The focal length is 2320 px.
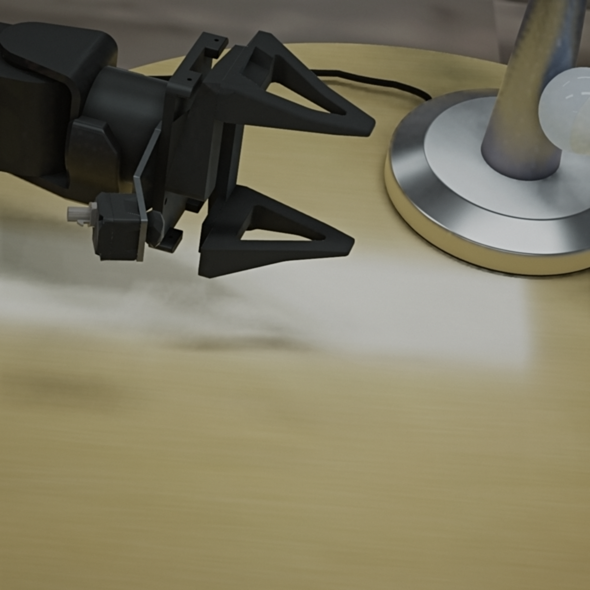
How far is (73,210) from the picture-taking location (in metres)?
1.136

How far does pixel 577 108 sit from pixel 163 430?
0.293 m

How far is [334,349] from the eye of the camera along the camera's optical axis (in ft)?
4.160

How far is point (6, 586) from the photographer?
3.667 feet

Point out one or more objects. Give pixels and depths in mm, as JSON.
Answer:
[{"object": "black power cord", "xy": [421, 93], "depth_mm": 1430}]

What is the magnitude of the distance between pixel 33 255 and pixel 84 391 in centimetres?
10.8

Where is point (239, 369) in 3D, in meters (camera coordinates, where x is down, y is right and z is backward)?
(0.040, -0.030, -1.247)

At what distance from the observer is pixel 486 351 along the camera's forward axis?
1.282 m

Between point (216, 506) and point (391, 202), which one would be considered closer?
point (216, 506)

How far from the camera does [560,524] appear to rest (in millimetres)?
1193

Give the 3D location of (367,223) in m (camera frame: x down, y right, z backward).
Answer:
(-0.042, 0.042, -1.349)

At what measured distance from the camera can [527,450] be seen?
123.0 cm

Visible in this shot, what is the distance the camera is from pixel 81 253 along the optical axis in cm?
129.9

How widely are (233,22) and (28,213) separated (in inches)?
55.48

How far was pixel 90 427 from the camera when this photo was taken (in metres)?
1.202

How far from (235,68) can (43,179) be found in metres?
0.129

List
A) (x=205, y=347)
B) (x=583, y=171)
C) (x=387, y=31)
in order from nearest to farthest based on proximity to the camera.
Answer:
(x=205, y=347) → (x=583, y=171) → (x=387, y=31)

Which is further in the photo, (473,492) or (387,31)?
(387,31)
